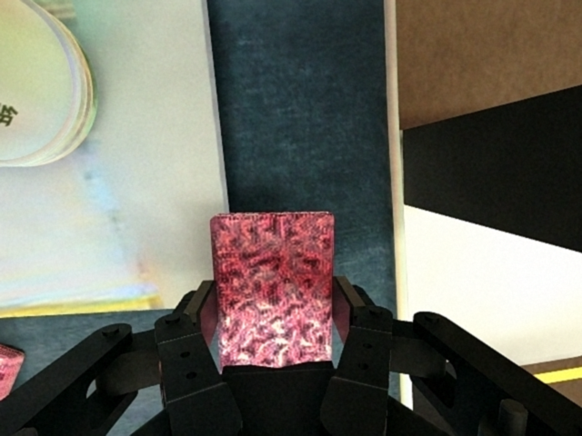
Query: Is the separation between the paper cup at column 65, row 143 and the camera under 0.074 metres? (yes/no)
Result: No
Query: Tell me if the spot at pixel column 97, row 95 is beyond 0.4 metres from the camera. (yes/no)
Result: No
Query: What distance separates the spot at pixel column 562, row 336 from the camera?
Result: Depth: 0.665 metres.
